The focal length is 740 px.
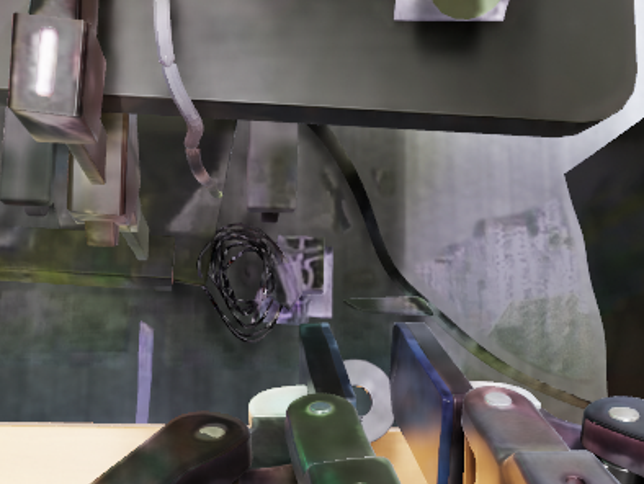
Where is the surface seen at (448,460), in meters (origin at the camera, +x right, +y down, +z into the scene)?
(0.023, 0.040, 0.137)

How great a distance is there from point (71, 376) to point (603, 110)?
91.6 centimetres

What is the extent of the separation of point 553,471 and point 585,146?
1183 mm

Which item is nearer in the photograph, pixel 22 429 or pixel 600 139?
pixel 22 429

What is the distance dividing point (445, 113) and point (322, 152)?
89.3cm

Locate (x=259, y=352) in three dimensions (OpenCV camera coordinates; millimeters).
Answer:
(-92, 161, 1068)

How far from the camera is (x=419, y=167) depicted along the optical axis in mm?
1161

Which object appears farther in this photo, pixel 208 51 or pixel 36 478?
pixel 208 51

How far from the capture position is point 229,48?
0.832ft

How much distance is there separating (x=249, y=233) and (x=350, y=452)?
1.004 metres

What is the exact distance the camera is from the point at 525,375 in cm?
109.4

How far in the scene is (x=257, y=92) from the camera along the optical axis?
251 mm

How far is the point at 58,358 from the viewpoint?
1.027 meters

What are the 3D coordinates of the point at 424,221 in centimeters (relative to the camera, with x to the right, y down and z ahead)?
(15.4, -3.1, 114.3)

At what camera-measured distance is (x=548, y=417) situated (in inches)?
5.23

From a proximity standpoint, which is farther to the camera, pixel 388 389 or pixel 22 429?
pixel 22 429

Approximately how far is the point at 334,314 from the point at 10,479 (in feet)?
2.956

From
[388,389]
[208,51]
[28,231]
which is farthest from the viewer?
[28,231]

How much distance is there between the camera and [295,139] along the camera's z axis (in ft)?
3.407

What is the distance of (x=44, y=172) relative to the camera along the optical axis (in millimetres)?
981

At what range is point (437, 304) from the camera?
1.118 m

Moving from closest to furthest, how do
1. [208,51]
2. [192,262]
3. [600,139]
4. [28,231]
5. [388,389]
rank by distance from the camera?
[388,389] < [208,51] < [28,231] < [192,262] < [600,139]

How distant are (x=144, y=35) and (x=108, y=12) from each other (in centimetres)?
1.5
